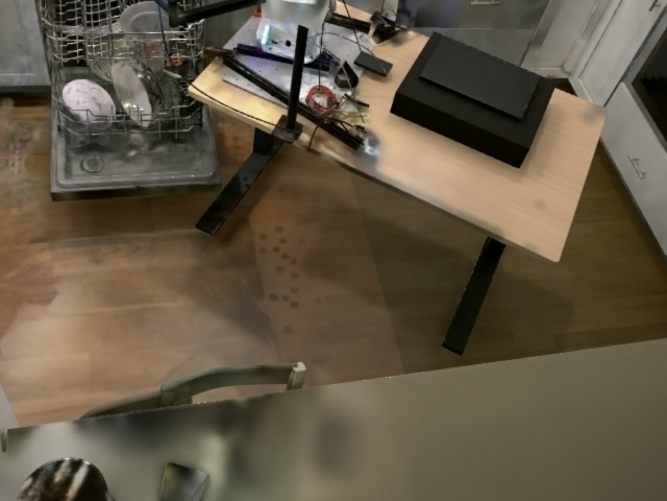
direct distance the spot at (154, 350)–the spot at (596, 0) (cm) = 237
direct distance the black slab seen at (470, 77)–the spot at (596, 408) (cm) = 115
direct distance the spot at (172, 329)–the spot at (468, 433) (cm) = 135
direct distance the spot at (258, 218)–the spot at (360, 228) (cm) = 41
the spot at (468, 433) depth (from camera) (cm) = 151
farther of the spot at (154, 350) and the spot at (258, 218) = spot at (258, 218)
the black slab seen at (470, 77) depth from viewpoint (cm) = 231
